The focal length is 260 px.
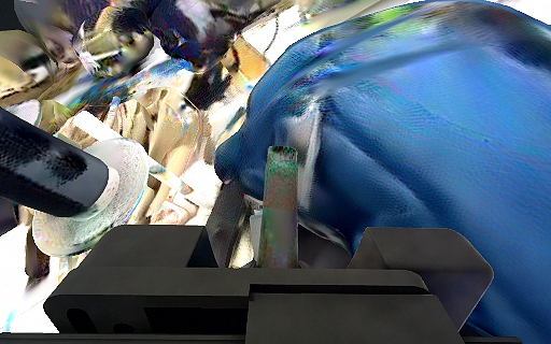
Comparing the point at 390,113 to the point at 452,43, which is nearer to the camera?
the point at 390,113

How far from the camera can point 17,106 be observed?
0.277 m

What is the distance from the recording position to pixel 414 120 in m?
0.211

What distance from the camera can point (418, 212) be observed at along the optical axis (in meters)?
0.202

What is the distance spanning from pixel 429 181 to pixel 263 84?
1.011 ft

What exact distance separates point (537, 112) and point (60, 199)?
1.149 feet

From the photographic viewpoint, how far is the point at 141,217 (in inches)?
17.44

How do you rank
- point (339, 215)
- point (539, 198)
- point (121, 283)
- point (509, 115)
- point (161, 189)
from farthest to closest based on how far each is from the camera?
point (161, 189), point (339, 215), point (509, 115), point (539, 198), point (121, 283)

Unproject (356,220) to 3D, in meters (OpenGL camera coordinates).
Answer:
(0.080, -0.048, -0.252)

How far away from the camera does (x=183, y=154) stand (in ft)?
1.570

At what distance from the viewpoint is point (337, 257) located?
308mm

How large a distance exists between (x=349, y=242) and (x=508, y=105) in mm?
174

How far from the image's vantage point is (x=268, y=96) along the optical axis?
0.392 metres

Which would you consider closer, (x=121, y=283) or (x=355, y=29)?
(x=121, y=283)

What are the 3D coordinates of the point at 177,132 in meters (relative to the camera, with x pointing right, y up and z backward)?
(-0.183, 0.073, -0.477)

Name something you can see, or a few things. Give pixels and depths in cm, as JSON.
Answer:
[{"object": "black thread cone", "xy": [32, 173], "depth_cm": 16.5}, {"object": "thread stand", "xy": [126, 163], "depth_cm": 22.8}]

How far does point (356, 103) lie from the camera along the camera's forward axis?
0.231m

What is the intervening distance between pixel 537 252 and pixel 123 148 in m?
0.322
